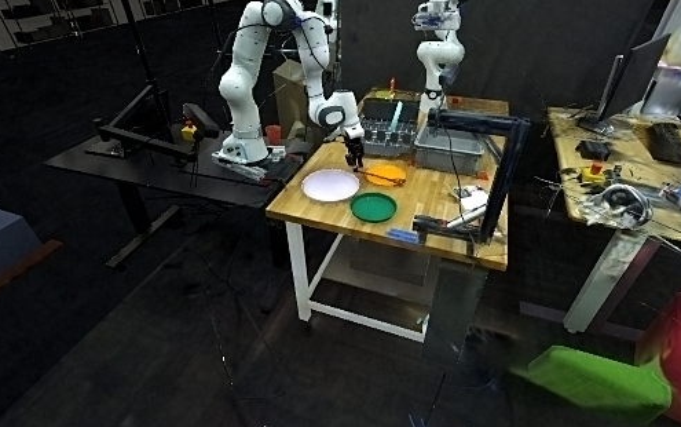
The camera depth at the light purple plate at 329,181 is 1.6 metres.
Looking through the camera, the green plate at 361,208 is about 1.4 metres away.
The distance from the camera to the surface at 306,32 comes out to 1.2 metres.
